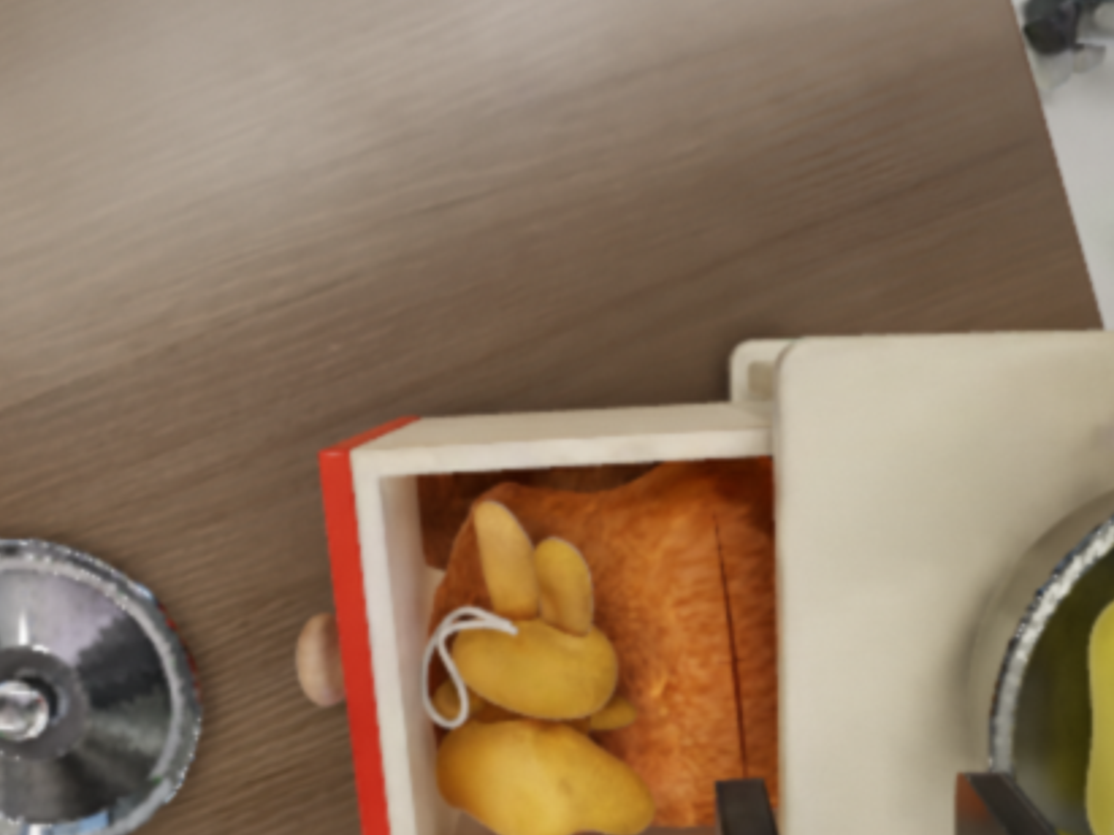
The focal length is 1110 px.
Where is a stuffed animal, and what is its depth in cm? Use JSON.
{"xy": [548, 706], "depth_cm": 24.8}
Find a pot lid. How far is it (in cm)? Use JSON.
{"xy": [17, 725], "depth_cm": 31.9}
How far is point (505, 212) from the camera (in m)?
0.32
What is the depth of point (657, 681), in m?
0.27
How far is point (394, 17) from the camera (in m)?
0.30
